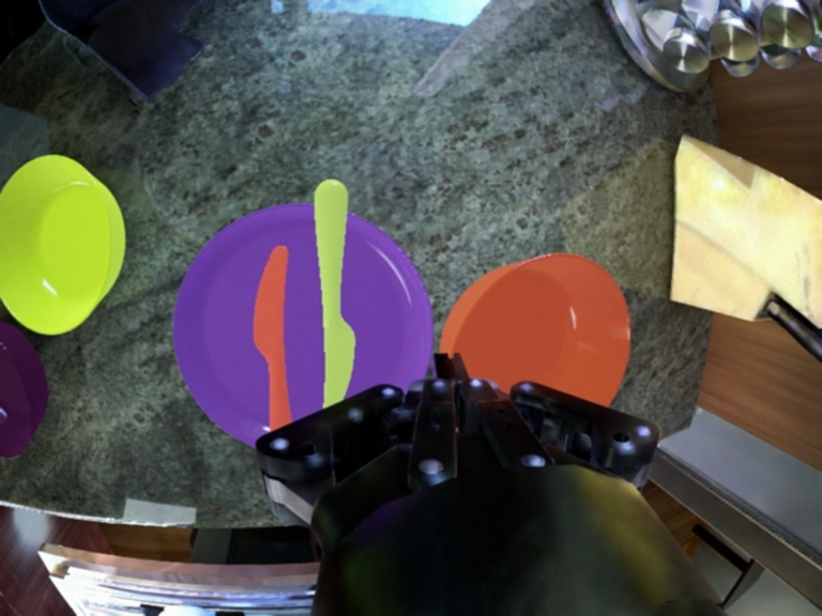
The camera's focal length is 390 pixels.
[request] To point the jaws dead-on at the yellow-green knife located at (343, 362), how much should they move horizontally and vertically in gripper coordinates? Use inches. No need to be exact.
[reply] The gripper should go 3 inches left and 1 inch down.
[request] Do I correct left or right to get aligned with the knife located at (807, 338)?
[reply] My answer: right.
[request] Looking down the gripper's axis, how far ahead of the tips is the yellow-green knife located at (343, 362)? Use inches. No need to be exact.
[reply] About 3 inches along the axis.
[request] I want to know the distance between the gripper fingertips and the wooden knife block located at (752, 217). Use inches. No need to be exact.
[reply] 12 inches.
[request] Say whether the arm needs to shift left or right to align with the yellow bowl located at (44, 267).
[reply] Left!
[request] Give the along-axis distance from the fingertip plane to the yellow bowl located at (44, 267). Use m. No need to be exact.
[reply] Roughly 0.03 meters.
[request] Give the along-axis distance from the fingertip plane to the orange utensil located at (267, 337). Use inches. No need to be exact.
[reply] 3 inches more.
